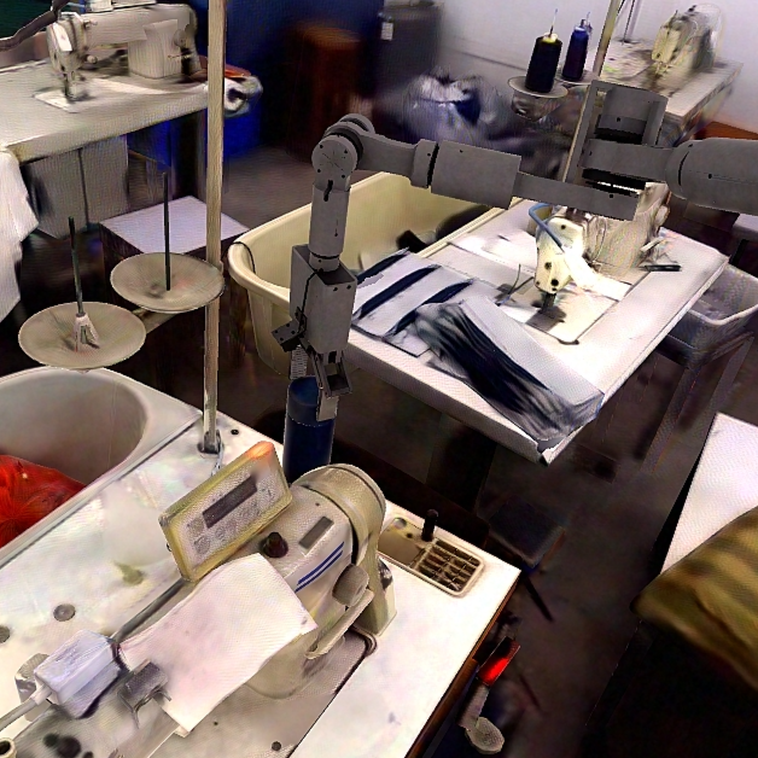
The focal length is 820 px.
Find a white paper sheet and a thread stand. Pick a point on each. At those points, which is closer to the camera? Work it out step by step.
White paper sheet: pixel (210, 653), depth ≈ 71.4 cm
Thread stand: pixel (108, 332), depth ≈ 88.1 cm
Compare the depths: 71.4 < 88.1
Answer: white paper sheet
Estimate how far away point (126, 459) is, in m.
1.194
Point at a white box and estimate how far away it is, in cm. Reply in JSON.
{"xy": [73, 654], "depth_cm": 67.0}
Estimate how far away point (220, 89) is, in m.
0.882
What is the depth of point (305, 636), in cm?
90.4
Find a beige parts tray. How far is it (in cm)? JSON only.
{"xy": [404, 549], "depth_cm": 111.8}
